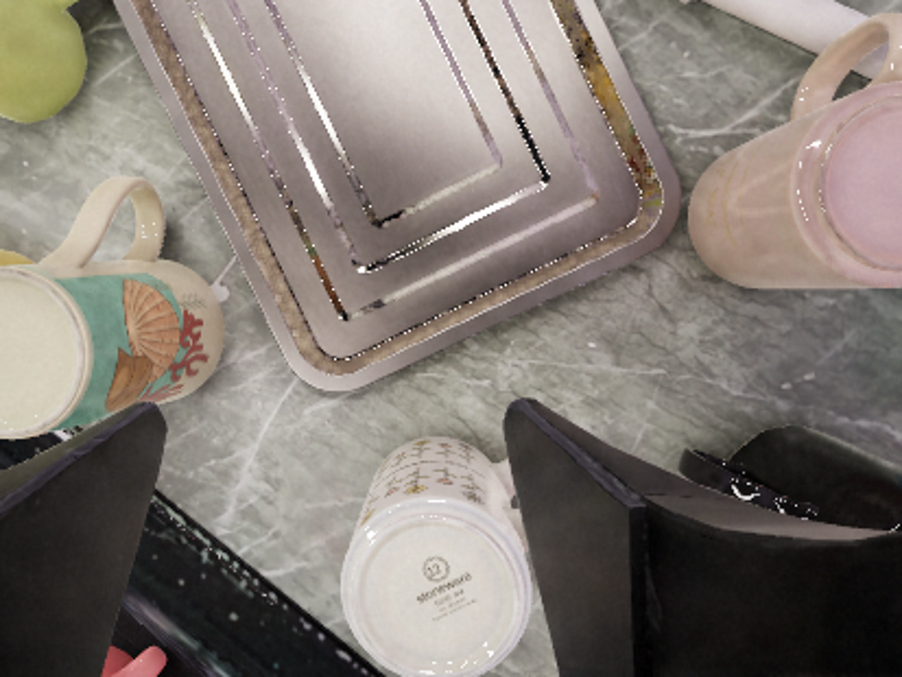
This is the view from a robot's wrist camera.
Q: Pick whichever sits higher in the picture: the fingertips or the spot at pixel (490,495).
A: the fingertips
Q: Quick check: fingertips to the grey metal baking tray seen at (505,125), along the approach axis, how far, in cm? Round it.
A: roughly 25 centimeters
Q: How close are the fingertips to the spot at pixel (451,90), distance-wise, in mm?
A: roughly 284 millimeters
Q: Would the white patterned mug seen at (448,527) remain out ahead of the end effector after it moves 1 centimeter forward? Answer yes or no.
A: yes
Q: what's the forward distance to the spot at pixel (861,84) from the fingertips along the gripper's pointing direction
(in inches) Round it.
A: roughly 10 inches
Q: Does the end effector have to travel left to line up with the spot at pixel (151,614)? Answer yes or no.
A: yes
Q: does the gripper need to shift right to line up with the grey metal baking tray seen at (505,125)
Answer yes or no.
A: yes
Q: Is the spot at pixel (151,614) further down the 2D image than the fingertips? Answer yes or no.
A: yes
